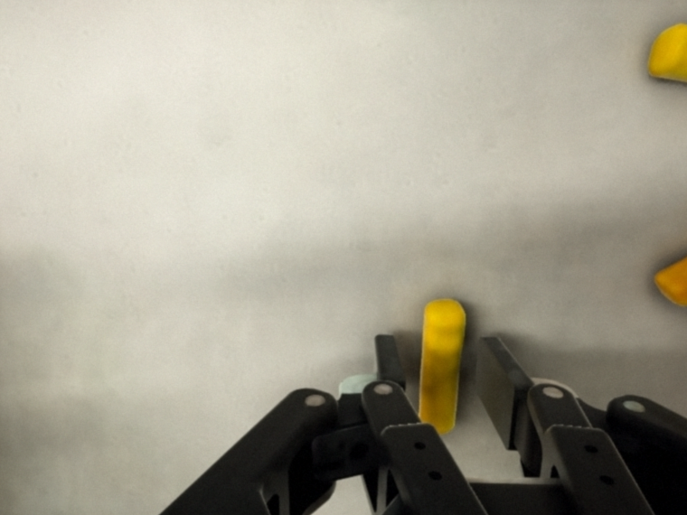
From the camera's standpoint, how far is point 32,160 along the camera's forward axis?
16.6 cm

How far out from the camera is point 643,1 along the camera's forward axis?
14.7 centimetres

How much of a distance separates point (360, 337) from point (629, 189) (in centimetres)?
10.9

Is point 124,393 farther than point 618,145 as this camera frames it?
Yes

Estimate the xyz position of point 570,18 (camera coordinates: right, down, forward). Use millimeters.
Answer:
(73, -77, 149)

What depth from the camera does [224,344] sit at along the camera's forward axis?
181mm

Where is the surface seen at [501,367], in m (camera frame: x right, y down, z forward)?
(0.049, 0.034, 0.144)

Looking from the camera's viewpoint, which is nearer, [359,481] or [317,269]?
[317,269]

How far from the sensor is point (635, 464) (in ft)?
0.375

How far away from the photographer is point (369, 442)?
0.120m

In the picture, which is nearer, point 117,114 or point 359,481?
point 117,114

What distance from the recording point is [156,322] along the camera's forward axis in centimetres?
17.9

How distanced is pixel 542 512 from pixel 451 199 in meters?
0.103

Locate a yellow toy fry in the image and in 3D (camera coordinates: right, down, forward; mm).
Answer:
[437, 367], at (34, 39, 166)

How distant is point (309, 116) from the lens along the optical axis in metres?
0.159

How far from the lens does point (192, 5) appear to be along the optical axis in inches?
5.98

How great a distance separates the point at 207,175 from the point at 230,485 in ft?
0.357

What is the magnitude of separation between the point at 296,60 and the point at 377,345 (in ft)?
0.327
